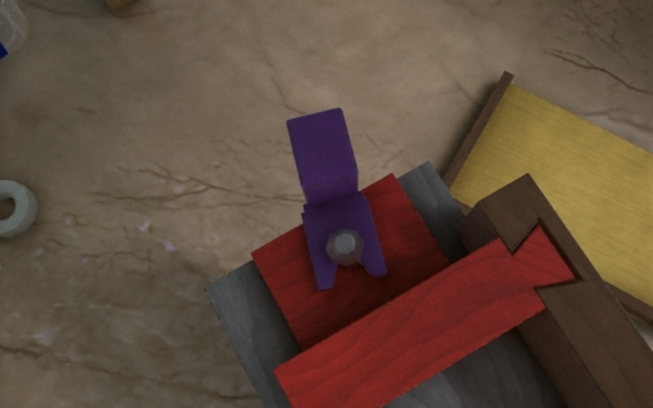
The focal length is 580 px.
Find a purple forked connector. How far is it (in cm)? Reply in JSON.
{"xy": [339, 209], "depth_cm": 15.0}
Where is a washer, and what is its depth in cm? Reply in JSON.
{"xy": [25, 214], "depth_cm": 31.2}
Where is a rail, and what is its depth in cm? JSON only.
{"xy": [590, 375], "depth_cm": 12.1}
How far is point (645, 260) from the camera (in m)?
0.296
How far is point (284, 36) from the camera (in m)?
0.342
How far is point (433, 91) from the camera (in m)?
0.329
